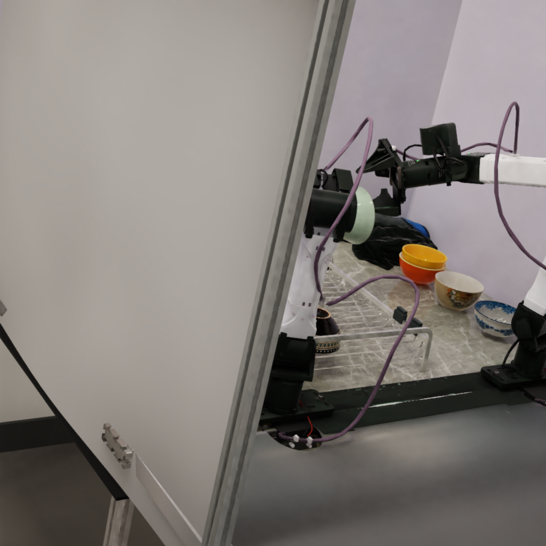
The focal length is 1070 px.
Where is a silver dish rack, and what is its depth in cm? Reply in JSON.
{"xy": [399, 318], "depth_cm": 219.9}
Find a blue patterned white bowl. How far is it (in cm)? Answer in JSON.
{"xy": [499, 318], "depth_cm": 243.8}
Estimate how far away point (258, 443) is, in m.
1.77
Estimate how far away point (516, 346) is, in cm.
237.6
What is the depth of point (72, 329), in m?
1.84
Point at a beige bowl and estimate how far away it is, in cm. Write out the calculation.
Pixel: (458, 290)
Opposite edges: (434, 284), (478, 299)
Apparent size = √((478 − 434)² + (299 − 284)²) = 46 px
Real size ≈ 10.5 cm
Distance from the camera = focal length × real size / apparent size = 1070 × 10.5 / 46 = 244.2 cm
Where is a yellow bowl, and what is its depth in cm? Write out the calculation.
Pixel: (411, 250)
Opposite edges: (402, 251), (445, 262)
Apparent size = √((445 − 402)² + (262 − 251)²) = 44 px
Real size ≈ 10.7 cm
Distance from the camera = focal length × real size / apparent size = 1070 × 10.7 / 44 = 260.2 cm
